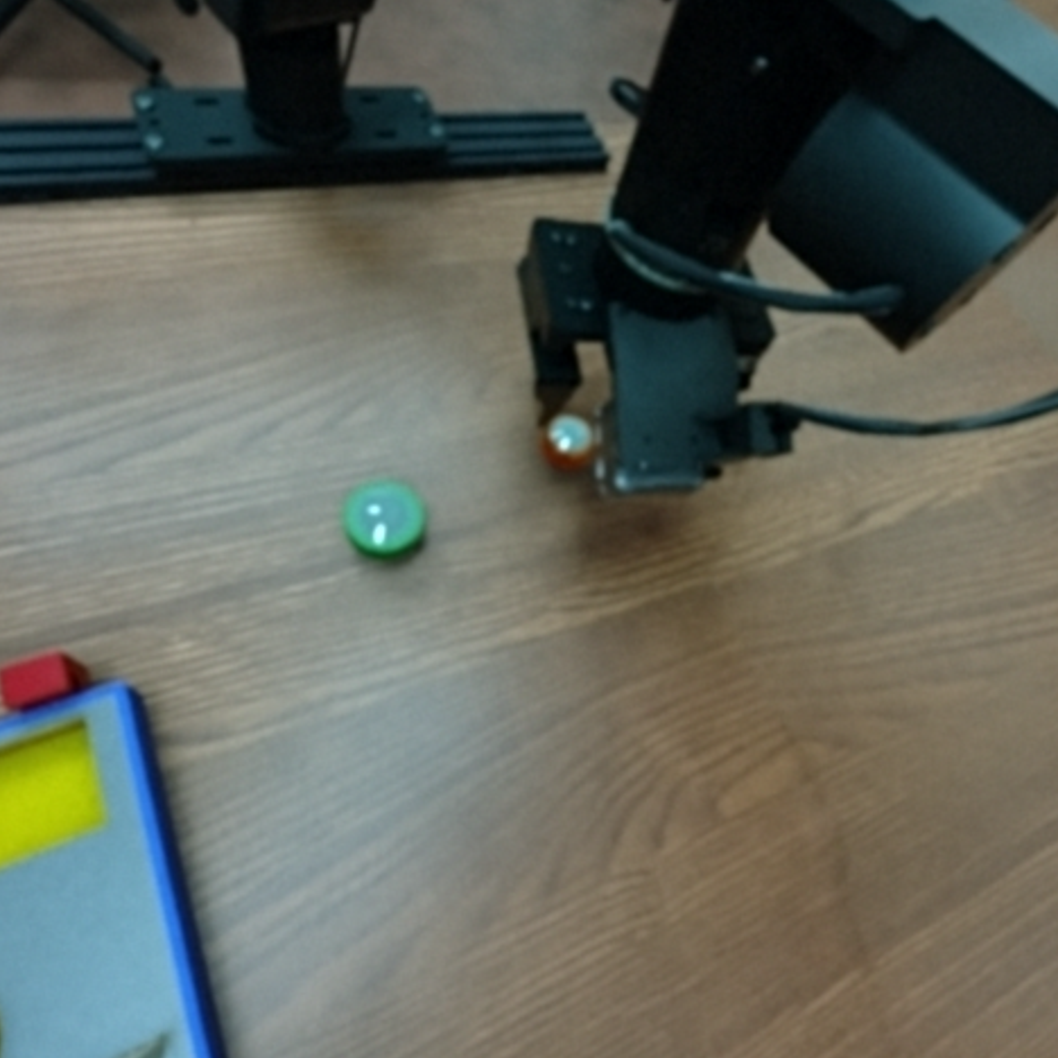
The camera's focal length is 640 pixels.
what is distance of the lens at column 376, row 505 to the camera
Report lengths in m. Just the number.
0.333

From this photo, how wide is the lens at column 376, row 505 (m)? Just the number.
0.039

